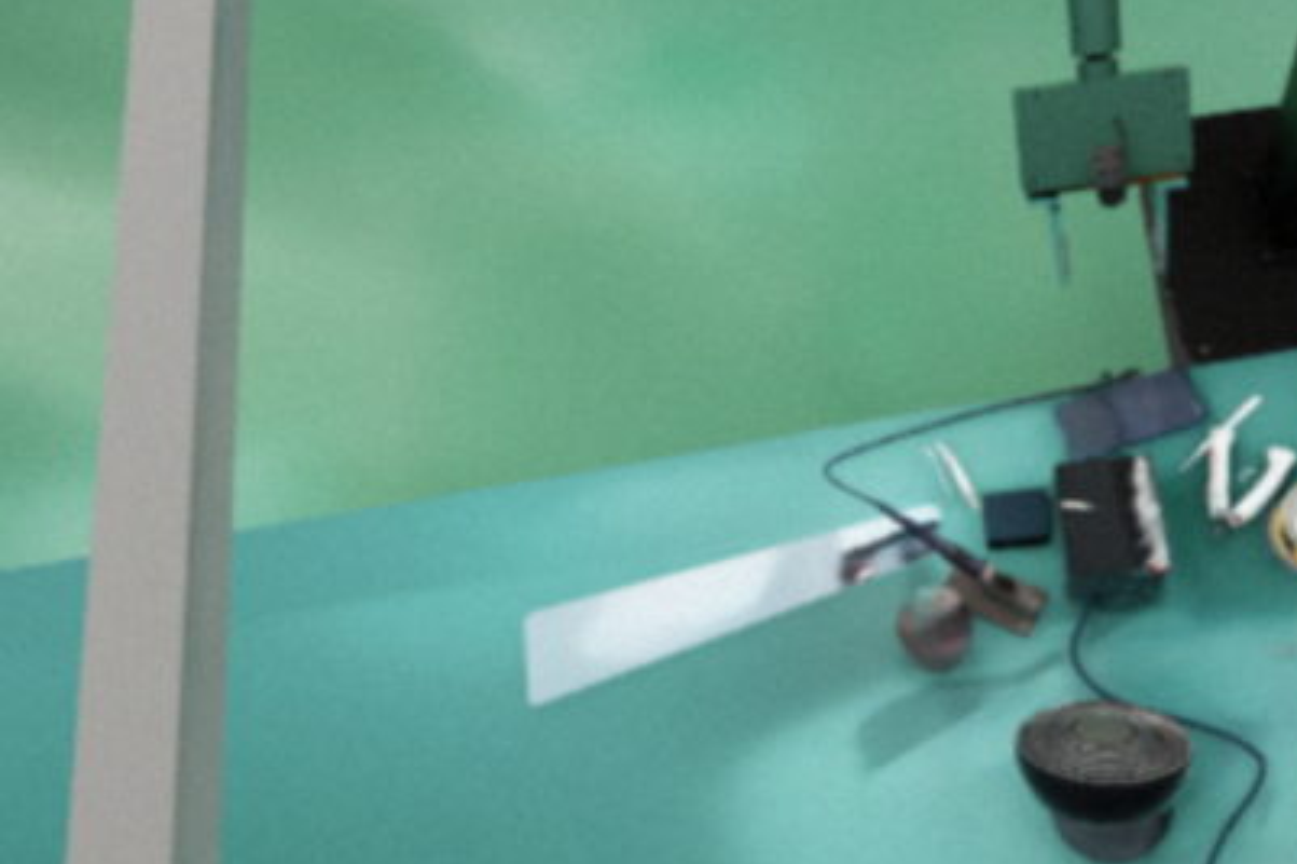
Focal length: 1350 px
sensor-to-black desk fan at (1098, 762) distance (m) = 1.4
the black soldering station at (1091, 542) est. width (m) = 0.1
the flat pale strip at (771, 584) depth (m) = 1.6
